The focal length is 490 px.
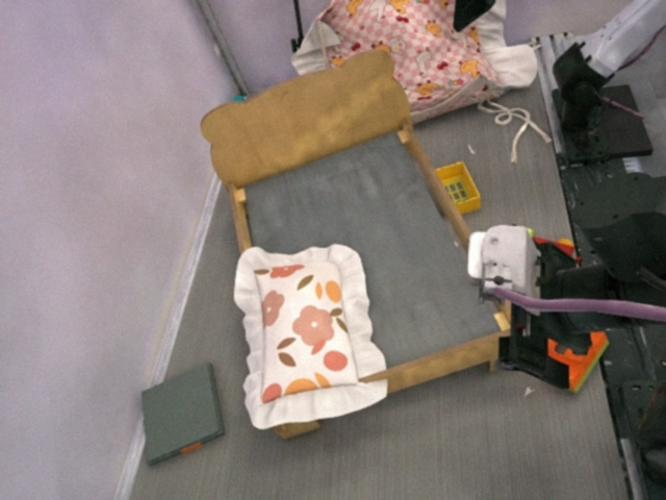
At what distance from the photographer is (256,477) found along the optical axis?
0.74 metres

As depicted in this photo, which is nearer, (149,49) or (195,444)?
(195,444)

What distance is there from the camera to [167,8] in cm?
102.8

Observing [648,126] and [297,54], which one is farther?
[297,54]

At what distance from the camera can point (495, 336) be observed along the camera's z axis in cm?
65.7

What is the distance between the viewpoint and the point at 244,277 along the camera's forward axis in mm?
803

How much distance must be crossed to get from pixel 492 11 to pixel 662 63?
359 millimetres

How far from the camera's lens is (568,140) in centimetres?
92.5

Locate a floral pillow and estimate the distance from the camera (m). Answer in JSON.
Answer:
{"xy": [305, 351], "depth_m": 0.679}

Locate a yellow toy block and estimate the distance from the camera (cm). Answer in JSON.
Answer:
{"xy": [453, 174], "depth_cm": 96.8}

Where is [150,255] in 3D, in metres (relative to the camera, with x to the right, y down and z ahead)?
(-0.341, 0.011, 0.920)

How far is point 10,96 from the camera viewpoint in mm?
649

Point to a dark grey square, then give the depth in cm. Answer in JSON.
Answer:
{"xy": [180, 417], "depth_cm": 80.8}

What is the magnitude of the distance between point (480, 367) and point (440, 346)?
0.317ft

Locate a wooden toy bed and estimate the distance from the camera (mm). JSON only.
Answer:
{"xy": [309, 171], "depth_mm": 968}

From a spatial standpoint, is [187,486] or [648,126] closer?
[187,486]

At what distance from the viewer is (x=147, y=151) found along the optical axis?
93.1cm

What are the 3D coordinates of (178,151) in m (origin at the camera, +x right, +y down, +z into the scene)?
(-0.325, -0.207, 1.036)

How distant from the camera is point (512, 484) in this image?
654mm

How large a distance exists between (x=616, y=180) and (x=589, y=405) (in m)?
0.44

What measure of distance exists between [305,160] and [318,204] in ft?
0.37
